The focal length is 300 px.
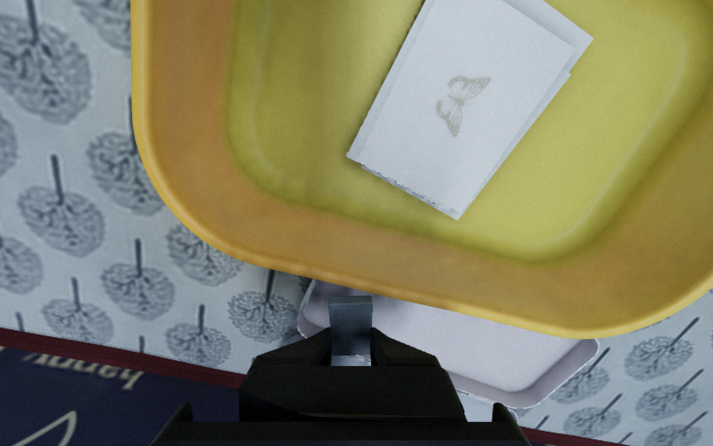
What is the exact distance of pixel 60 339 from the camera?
23.9 cm

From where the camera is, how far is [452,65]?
0.138 meters

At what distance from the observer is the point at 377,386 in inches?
3.78

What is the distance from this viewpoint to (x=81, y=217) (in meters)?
0.192

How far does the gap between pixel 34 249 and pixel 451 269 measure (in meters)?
0.272

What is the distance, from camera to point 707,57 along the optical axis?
138mm

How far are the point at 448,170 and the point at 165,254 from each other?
0.627ft

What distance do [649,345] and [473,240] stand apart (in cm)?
18.4

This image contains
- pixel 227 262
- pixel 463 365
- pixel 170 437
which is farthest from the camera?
pixel 463 365

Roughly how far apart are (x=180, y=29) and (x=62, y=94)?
111 millimetres

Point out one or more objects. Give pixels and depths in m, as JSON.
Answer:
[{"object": "white card", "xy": [479, 65], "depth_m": 0.138}]

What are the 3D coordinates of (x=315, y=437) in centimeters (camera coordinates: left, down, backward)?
(1.0, 5.6, -7.7)

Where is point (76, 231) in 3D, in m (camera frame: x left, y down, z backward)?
(0.183, 0.006, -0.196)

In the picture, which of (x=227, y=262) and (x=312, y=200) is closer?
(x=312, y=200)

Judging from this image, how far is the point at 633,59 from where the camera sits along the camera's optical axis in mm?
145

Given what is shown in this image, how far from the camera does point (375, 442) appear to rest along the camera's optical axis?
7.6 centimetres

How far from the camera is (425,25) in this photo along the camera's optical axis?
13.2 cm

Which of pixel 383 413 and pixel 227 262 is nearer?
pixel 383 413
